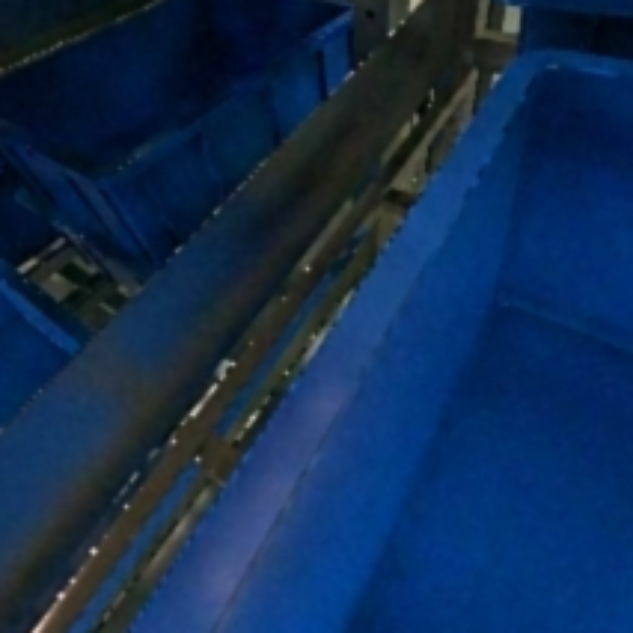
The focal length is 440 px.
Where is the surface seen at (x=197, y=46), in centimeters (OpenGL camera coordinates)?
(-21.5, 52.0, -73.1)

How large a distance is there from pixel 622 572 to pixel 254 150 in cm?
50.4

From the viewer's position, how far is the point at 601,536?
19.6 centimetres

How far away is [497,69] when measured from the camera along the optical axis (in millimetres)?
430

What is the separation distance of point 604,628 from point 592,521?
0.03 metres

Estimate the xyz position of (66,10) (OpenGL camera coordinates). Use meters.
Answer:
(-0.165, 0.211, -0.264)

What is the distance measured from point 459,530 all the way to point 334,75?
0.58 meters

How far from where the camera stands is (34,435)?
244mm

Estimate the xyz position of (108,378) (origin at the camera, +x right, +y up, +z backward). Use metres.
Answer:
(-0.108, -0.021, -0.264)

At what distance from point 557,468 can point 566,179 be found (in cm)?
12.6

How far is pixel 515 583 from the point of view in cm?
19.5

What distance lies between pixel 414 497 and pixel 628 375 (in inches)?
4.75

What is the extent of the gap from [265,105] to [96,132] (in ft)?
1.13

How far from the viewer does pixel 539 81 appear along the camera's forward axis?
0.14m

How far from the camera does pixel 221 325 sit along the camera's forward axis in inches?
12.83

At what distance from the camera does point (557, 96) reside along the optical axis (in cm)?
14.2

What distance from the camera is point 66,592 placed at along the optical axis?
0.975 feet

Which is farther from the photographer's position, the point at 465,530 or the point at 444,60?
the point at 444,60

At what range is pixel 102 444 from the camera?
0.940ft
